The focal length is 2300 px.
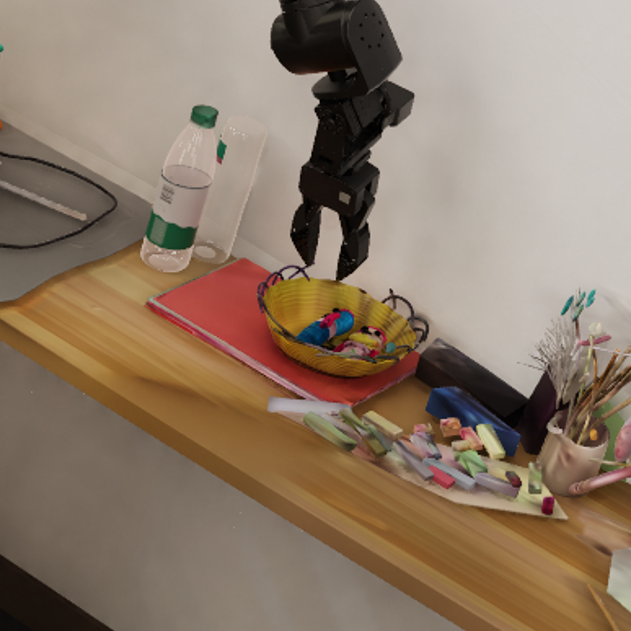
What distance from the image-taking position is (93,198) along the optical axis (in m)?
3.089

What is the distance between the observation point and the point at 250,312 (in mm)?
2934

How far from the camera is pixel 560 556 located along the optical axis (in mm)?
2657

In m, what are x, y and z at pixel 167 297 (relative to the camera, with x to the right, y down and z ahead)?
(-0.187, -0.023, 2.907)

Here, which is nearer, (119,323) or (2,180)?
(119,323)

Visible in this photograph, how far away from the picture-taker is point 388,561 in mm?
2554

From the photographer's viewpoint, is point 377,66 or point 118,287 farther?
point 118,287

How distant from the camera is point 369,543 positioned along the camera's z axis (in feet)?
8.441

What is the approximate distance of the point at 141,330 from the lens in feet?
9.334

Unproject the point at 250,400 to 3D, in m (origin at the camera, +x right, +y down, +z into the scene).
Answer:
(-0.078, 0.102, 2.772)

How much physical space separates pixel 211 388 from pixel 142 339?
0.387ft

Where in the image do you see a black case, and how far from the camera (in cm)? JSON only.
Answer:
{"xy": [496, 392], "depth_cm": 285.8}

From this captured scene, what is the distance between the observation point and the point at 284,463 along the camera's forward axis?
2.669m

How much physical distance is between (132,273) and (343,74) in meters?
0.468

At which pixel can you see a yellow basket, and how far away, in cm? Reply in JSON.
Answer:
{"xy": [284, 320], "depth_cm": 291.3}

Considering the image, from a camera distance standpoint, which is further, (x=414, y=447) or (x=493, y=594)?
(x=414, y=447)

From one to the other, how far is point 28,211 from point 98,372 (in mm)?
356

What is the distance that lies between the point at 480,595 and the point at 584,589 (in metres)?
0.140

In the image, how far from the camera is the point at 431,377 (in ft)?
9.475

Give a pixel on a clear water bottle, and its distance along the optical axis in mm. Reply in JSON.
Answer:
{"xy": [167, 238], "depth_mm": 2965}
